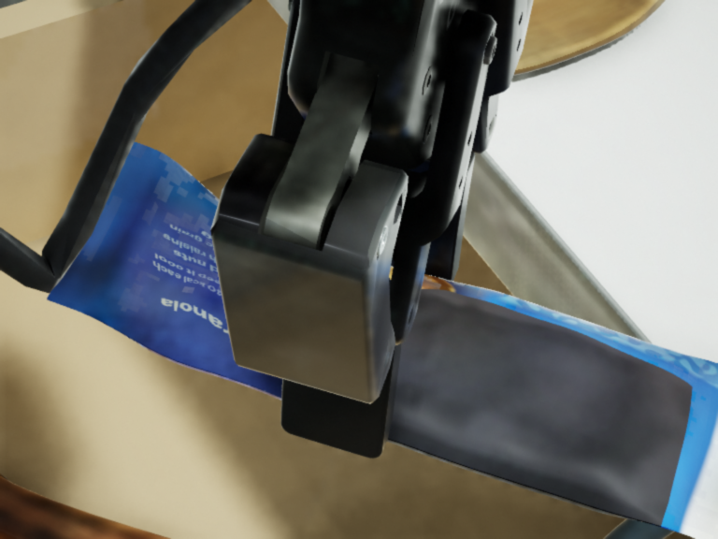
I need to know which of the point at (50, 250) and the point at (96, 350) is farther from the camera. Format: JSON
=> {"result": "point at (96, 350)"}
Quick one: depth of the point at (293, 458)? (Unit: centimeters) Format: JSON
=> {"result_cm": 78.7}
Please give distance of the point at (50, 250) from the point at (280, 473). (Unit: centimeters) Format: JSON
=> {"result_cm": 42.1}
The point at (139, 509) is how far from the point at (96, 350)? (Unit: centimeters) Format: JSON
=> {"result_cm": 6.4}
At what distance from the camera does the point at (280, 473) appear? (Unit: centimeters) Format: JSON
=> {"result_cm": 78.2}
